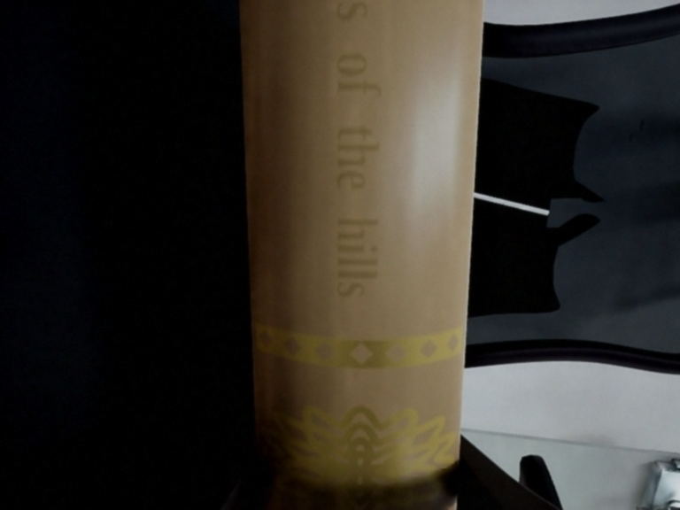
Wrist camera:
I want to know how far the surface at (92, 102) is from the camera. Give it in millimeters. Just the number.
86
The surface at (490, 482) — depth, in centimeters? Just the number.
6.8
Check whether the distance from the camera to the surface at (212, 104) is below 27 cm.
yes
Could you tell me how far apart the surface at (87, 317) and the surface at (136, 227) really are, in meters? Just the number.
0.026
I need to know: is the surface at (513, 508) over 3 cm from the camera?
yes
